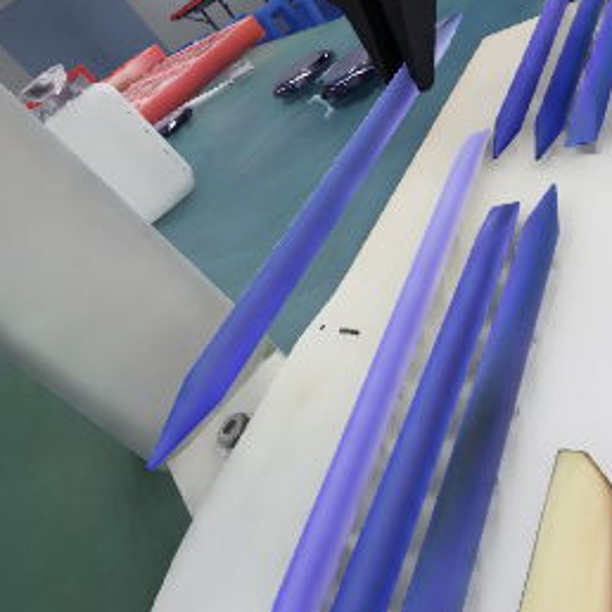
1. What's the straight distance from point <43, 428> over to point <195, 86>?
A) 81.8 cm
B) 35.9 cm
C) 54.2 cm
C
2. Can you measure point <148, 105> to point <390, 98>?
A) 61.1 cm
B) 102.5 cm
A
3. How distant is point <601, 385> from point <390, 283>?
A) 7.1 cm
B) 13.9 cm
C) 1.8 cm
D) 3.6 cm
A
4. Estimate how far from the lens point <314, 463> is.
A) 23.1 cm
B) 14.1 cm
B
5. Which is nearer to the camera, would you say: point <195, 86> or point <601, 385>?
A) point <601, 385>
B) point <195, 86>
A
6. What's the range from the camera to point <390, 283>?
A) 31.4 cm
B) 16.6 cm
B
7. Estimate the distance between the camera and point <390, 98>.
A) 8.3 cm
B) 14.9 cm
B
8. Is the separation between point <43, 428> and the camera under 40 cm?
A) No
B) Yes
B
